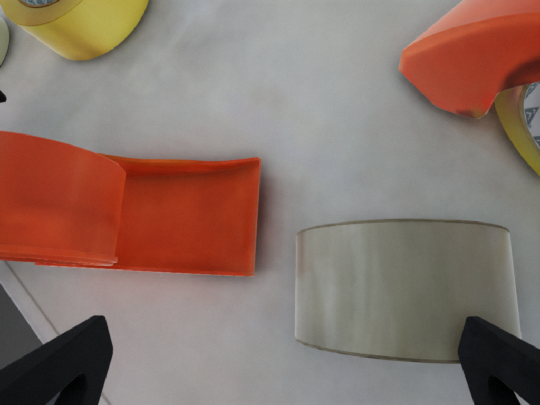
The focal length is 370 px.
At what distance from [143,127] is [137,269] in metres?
0.11

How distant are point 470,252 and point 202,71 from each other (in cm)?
22.1

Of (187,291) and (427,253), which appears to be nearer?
(427,253)

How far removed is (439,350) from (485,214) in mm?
109

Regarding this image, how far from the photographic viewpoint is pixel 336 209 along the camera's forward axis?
0.22 m

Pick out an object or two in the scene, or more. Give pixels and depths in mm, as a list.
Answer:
- beige tape roll [376, 278]: 125 mm
- orange tape dispenser [105, 206]: 158 mm

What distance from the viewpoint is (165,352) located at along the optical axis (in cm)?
23.6

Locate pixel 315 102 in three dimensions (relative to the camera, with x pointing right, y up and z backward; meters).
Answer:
(0.029, 0.064, -0.241)

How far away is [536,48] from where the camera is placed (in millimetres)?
118

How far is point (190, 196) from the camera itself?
250 millimetres

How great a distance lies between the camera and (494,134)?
204mm

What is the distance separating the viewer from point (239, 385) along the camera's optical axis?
217mm

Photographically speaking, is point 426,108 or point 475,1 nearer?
point 475,1

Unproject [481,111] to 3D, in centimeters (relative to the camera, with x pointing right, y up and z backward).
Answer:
(9.7, 4.2, -17.2)

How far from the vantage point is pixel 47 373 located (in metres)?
0.08

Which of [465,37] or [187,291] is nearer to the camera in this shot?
[465,37]

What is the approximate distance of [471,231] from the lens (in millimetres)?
125

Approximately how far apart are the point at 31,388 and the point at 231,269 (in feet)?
0.49
